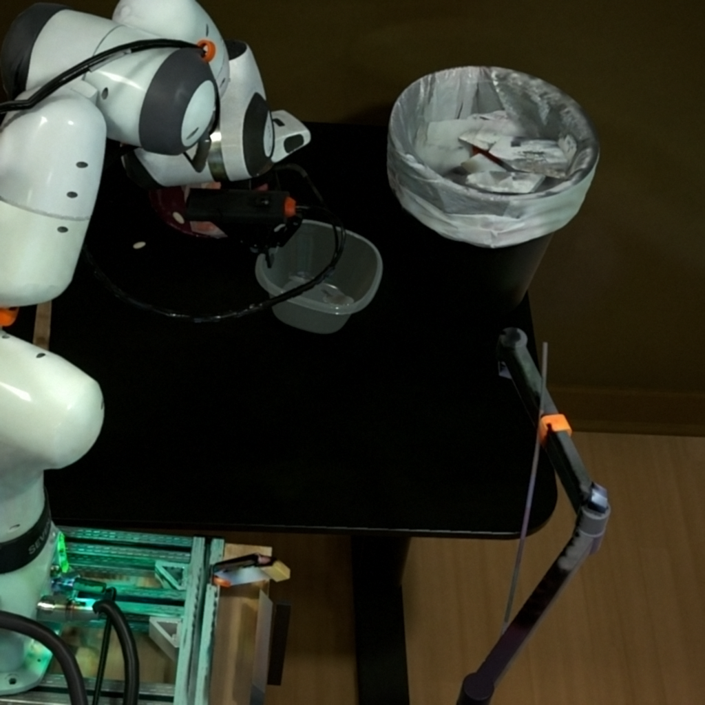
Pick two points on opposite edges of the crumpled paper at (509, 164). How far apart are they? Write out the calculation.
Physical size: about 14.0 cm
Edges: (466, 159), (567, 171)
Apparent size = sqrt((567 - 466)^2 + (171 - 159)^2) = 102 px
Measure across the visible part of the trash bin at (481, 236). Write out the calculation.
Physical size: about 35.6 cm
Edges: (492, 66), (492, 320)
Apparent size = 320 - 66 = 254 px
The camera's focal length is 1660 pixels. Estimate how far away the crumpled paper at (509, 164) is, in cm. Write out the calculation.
Depth = focal length * physical size / apparent size = 1660 * 14.0 / 102 = 227.8 cm
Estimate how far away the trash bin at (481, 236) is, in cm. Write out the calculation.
Depth = focal length * physical size / apparent size = 1660 * 35.6 / 254 = 232.7 cm
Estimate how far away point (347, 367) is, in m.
2.296
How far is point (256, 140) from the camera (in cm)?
199.3
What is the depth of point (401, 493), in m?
2.155
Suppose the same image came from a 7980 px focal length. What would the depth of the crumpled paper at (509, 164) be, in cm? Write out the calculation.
Depth = focal length * physical size / apparent size = 7980 * 14.0 / 102 = 1095.3 cm
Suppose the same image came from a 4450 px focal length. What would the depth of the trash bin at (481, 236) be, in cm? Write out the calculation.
Depth = focal length * physical size / apparent size = 4450 * 35.6 / 254 = 623.7 cm
